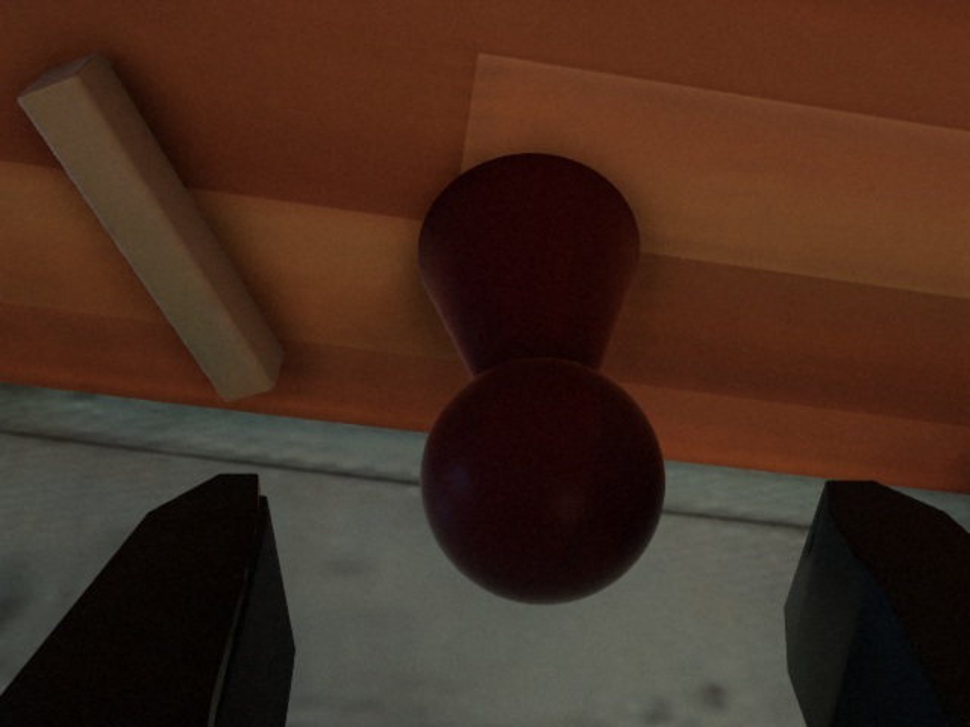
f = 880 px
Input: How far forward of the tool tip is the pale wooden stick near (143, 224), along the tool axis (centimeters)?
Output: 6.2 cm.
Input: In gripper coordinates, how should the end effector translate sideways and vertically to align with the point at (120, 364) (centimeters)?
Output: Left by 7.8 cm; down by 2.2 cm.
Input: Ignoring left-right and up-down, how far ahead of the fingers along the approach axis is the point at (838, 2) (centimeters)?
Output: 6.9 cm.
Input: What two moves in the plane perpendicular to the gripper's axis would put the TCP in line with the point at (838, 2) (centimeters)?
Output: Right by 4.6 cm; up by 4.6 cm.
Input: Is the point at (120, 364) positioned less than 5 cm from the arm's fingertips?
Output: No.
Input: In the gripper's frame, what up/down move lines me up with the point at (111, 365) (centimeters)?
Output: Down by 2.3 cm.
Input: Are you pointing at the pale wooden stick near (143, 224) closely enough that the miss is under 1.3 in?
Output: No.
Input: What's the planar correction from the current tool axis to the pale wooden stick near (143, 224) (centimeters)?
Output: Left by 6.1 cm; up by 1.4 cm.
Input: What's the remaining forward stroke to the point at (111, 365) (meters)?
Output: 0.079 m.
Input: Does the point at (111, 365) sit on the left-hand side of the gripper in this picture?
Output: Yes.
